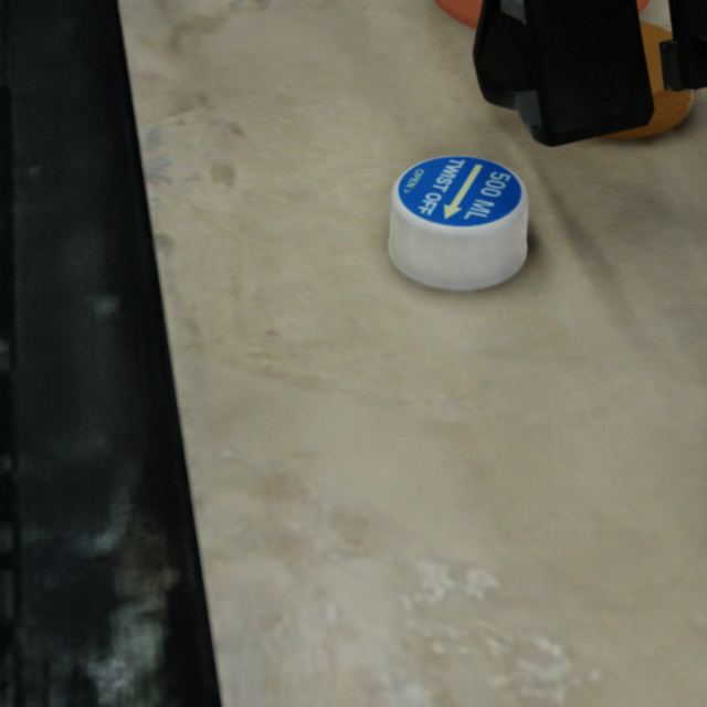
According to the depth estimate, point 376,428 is 0.292m from the camera.
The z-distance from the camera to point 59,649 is 0.271m.
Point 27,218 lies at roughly 0.371m from the camera.
